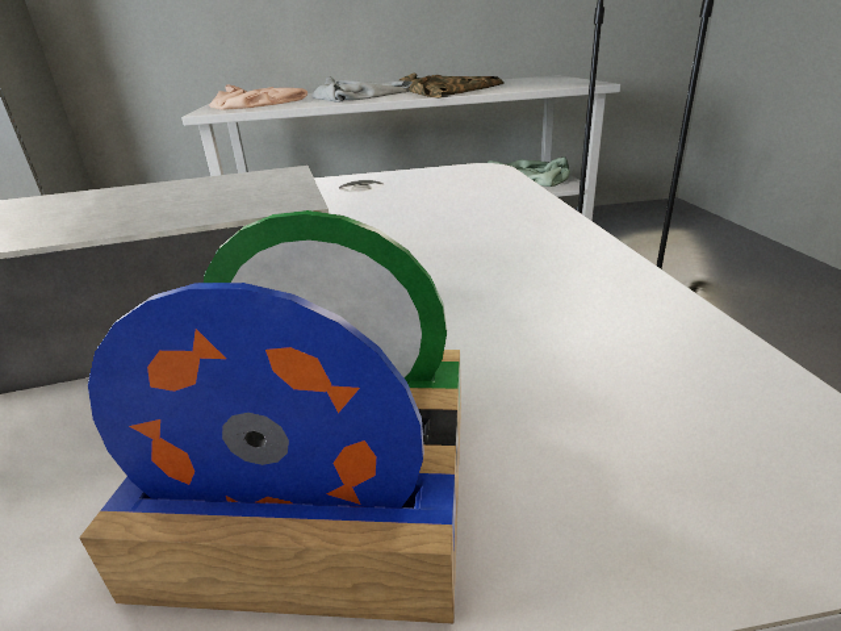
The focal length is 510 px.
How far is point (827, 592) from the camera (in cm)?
19.4
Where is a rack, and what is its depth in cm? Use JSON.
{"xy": [136, 552], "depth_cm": 18.7}
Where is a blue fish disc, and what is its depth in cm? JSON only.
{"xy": [323, 384], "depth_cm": 16.7}
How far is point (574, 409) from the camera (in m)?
0.295
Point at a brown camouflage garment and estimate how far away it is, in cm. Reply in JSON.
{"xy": [422, 88], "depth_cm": 189.6}
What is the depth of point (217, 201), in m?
0.376
